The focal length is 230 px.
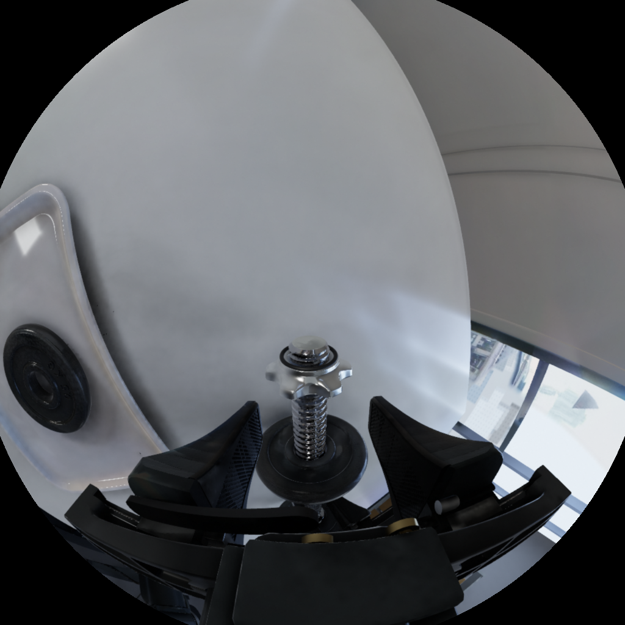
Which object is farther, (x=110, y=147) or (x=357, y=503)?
(x=357, y=503)

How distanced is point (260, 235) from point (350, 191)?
8.3 cm

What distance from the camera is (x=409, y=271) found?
226 mm

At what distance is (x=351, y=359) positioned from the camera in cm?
22.1

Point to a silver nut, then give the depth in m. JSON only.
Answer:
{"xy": [290, 384], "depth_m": 0.121}

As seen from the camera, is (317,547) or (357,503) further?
(357,503)

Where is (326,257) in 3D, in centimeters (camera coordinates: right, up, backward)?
(1.1, 4.3, -17.8)

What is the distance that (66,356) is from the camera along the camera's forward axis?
8.9cm

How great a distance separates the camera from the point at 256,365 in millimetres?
176

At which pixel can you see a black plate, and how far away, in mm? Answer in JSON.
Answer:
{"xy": [58, 356], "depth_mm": 84}

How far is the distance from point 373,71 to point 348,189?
0.155 metres

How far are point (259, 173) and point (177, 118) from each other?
7.5 centimetres

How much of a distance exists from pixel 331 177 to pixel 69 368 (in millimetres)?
237

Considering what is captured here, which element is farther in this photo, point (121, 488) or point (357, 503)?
point (357, 503)

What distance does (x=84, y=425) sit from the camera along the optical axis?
10.9 centimetres

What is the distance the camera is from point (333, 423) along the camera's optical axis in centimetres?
18.9

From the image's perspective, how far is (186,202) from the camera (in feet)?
0.396

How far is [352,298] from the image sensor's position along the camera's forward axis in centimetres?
20.0

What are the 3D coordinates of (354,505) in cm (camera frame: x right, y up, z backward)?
(4.2, -18.9, -16.9)
